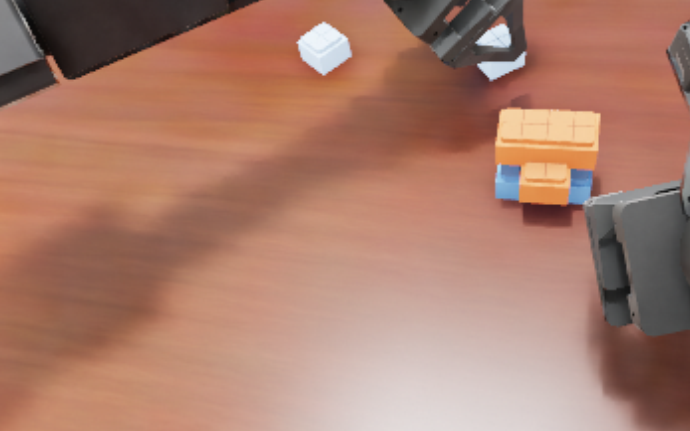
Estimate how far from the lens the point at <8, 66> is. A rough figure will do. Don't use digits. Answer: thirty-five centimetres
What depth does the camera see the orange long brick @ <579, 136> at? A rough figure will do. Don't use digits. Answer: forty-five centimetres
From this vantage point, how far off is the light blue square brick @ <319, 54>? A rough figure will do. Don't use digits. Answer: sixty centimetres
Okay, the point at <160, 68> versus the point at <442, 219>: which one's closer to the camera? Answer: the point at <442, 219>
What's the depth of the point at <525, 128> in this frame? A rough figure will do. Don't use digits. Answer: forty-six centimetres
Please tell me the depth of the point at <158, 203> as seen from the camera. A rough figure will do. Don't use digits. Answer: fifty-seven centimetres
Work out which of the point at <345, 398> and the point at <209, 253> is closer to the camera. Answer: the point at <345, 398>
